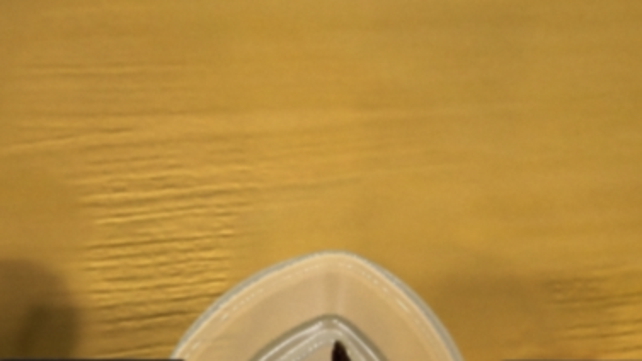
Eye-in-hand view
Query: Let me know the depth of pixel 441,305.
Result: Around 31.2 centimeters.
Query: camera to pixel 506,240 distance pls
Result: It's roughly 32.9 centimeters from the lens.
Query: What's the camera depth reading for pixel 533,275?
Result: Depth: 32.0 centimeters.
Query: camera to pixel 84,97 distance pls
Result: Looks like 37.6 centimeters.
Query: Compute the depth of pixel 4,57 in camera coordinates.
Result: Its depth is about 39.2 centimeters.
